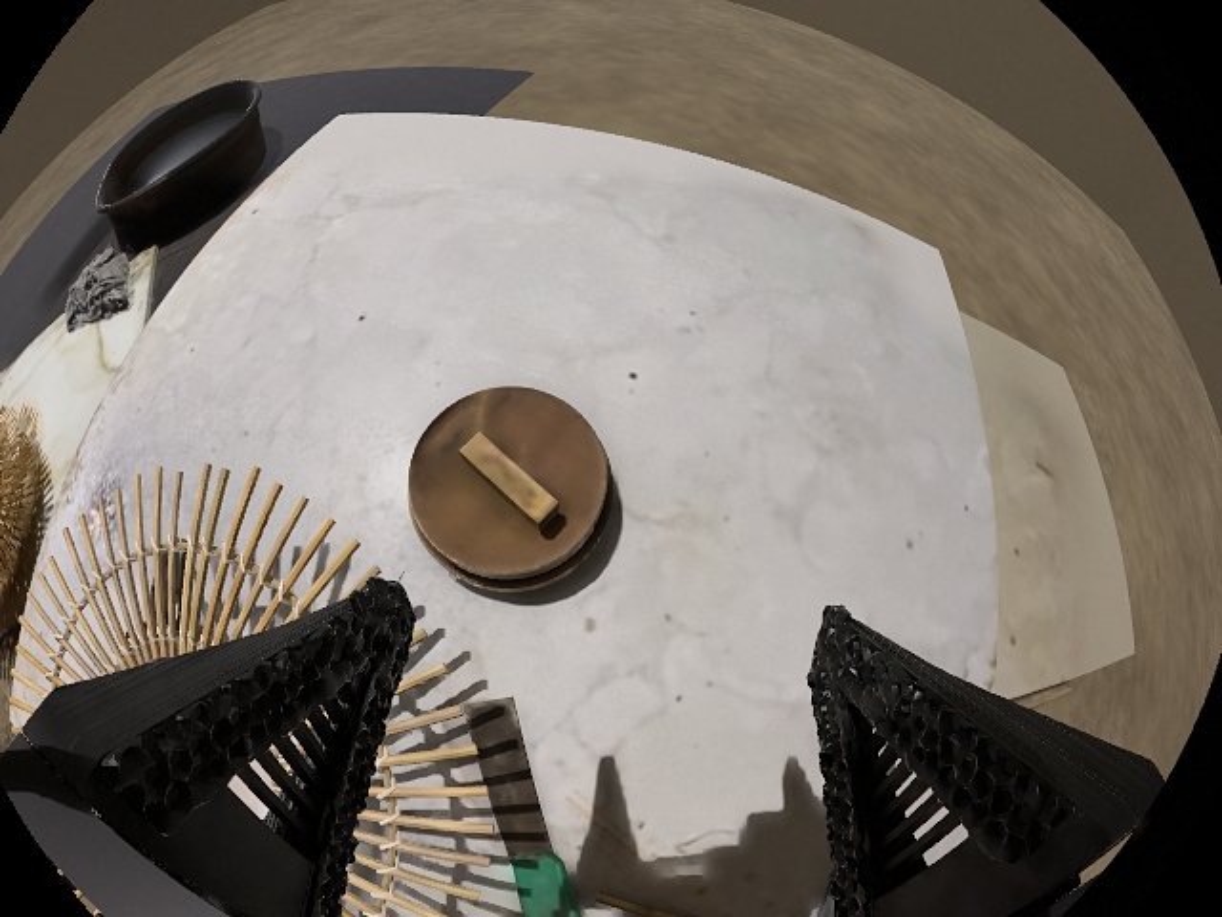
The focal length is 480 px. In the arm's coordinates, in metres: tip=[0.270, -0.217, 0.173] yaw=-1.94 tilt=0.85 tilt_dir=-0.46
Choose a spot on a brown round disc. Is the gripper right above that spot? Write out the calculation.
Brown round disc: at (493, 470)
Going straight down, the gripper lands at: (578, 644)
Offset right in the image ≈ -0.051 m
Offset up in the image ≈ 0.078 m
Image right, in the arm's axes = (cos(yaw), sin(yaw)) = (cos(-1.94), sin(-1.94)) = (-0.361, -0.933)
Image up, in the arm's axes = (-sin(yaw), cos(yaw)) = (0.933, -0.361)
Move = offset right * image right + offset up * image up = -0.051 * (-0.361, -0.933) + 0.078 * (0.933, -0.361) = (0.091, 0.019) m
Goal = tip + move = (0.270, -0.217) + (0.091, 0.019) = (0.361, -0.198) m
Distance to move = sqrt(0.091^2 + 0.019^2) = 0.093 m
Lined up (within 0.02 m)? 0.093 >= 0.02, so no
